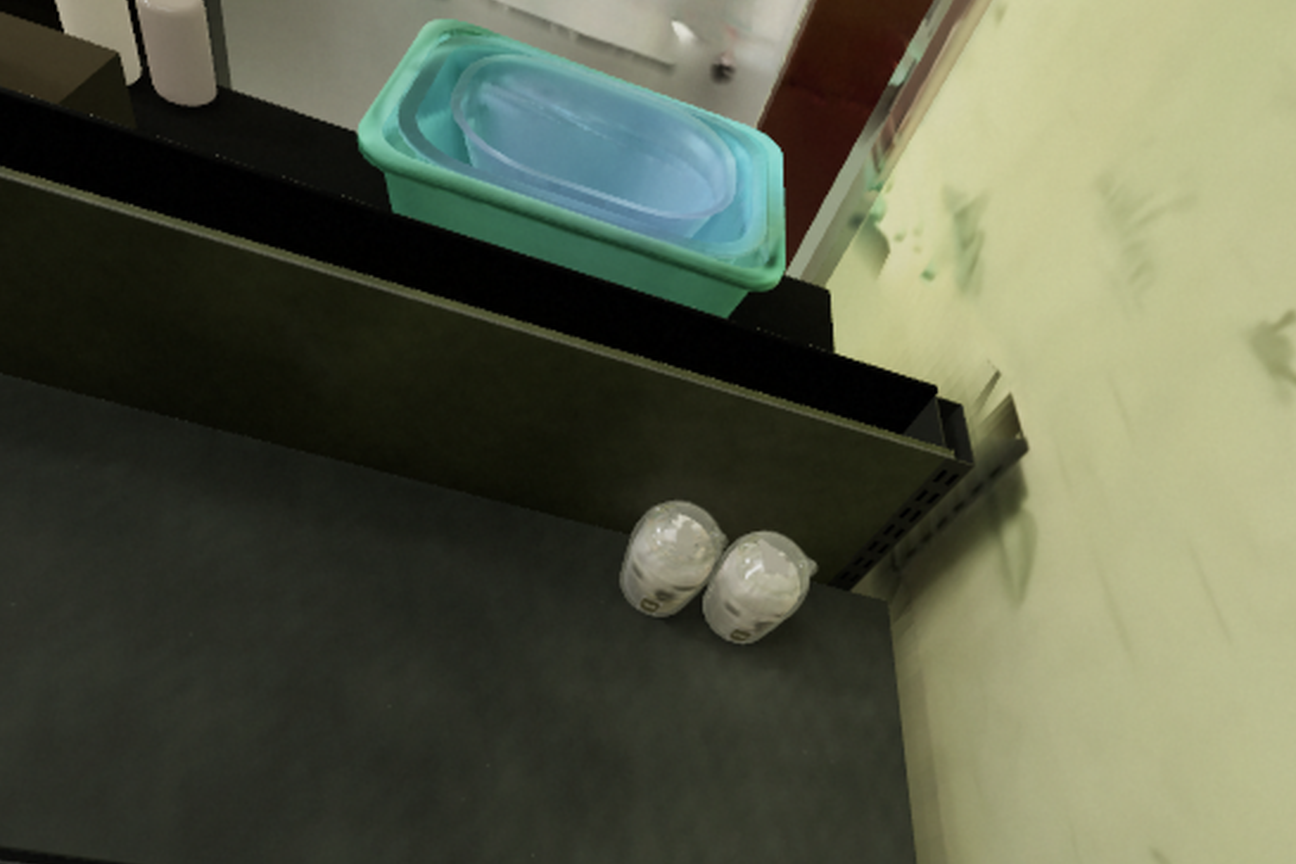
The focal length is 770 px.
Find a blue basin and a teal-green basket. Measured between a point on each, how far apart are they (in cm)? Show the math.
Blue basin: at (596, 162), depth ≈ 81.2 cm
Teal-green basket: at (426, 117), depth ≈ 67.9 cm
Gap across the image ≈ 14.2 cm
Depth gap = 81.2 - 67.9 = 13.3 cm
Straight-line distance = √(gap across the image² + depth gap²) = √(14.2² + 13.3²) = 19.5 cm
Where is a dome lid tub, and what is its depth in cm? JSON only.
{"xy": [722, 604], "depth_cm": 62.0}
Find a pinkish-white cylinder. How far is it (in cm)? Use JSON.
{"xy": [191, 70], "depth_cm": 80.1}
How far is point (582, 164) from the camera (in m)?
0.813
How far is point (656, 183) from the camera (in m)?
0.817
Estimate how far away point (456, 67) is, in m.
0.741
